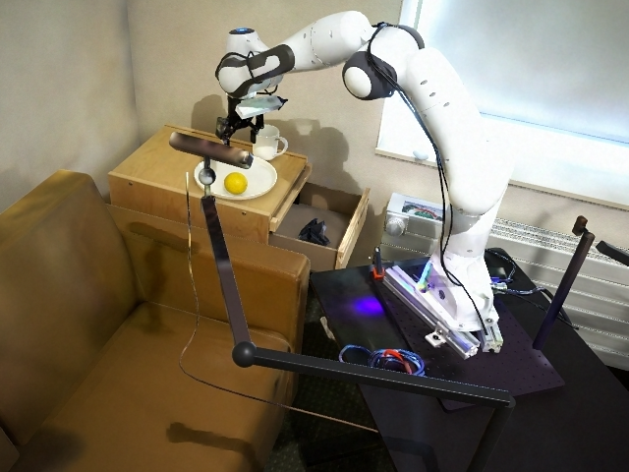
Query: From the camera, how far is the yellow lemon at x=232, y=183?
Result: 1.81 meters
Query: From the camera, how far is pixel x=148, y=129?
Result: 2.36 meters
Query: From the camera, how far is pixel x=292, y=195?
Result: 1.96 meters
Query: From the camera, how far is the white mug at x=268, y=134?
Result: 2.06 meters
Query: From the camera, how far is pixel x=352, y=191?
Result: 2.24 meters
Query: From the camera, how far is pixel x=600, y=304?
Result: 2.06 meters
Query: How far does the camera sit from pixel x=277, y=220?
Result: 1.82 meters
